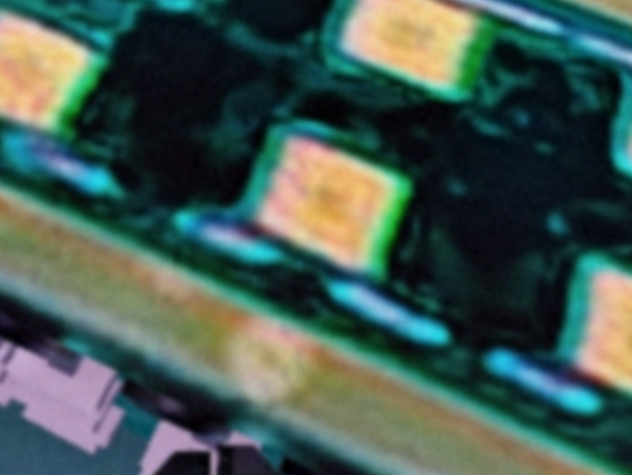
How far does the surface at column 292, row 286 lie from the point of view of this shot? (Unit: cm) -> Its depth is about 12 centimetres.
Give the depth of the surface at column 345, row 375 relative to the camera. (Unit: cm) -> Roughly 11 centimetres.
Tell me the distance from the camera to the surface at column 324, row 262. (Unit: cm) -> It's roughly 12 centimetres from the lens.
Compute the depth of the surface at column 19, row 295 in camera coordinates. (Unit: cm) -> 11 centimetres from the camera.
